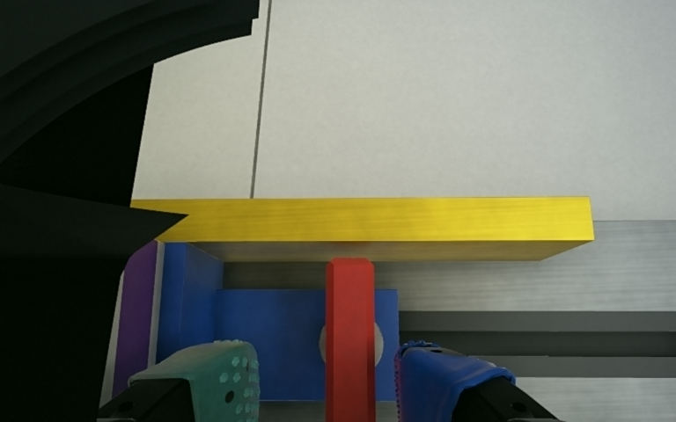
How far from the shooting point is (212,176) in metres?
0.246

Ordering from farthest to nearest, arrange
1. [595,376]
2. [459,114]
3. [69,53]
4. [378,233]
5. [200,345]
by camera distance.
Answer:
[459,114], [595,376], [378,233], [200,345], [69,53]

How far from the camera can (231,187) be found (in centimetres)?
24.5

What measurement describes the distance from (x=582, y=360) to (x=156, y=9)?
179 millimetres

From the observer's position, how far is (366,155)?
246 millimetres

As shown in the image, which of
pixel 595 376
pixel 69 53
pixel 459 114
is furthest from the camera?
pixel 459 114

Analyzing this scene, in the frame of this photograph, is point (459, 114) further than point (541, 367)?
Yes

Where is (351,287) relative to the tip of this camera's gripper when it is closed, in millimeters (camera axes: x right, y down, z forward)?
(6, -20, 0)

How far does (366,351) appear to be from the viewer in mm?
123

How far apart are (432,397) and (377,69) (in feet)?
0.627

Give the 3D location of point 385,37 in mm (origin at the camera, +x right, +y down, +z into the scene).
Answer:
(24, -89, 261)

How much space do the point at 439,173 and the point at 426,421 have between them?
0.513 ft

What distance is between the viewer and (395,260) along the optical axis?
17.2cm

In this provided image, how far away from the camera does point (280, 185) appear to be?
0.244m

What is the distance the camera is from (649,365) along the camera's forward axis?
16.3 cm

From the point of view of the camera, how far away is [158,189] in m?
0.245

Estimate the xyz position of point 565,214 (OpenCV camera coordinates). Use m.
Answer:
(0.060, 0.001, 0.135)

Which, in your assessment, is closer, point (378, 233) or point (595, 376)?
point (378, 233)

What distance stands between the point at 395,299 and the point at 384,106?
0.120 meters

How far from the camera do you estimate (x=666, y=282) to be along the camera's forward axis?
0.555ft

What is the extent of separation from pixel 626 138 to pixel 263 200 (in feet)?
0.633

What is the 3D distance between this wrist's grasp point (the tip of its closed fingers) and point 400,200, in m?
0.048

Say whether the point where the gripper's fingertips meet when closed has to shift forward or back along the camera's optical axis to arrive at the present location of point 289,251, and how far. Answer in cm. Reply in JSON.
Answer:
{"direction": "forward", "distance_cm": 2.7}

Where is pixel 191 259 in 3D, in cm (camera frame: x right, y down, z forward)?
(-4.0, 1.3, 14.0)

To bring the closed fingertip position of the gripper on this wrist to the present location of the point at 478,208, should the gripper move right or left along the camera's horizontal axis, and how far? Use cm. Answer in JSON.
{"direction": "right", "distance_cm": 4.0}

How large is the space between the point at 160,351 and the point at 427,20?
20.9 centimetres

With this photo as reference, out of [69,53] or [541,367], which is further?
[541,367]
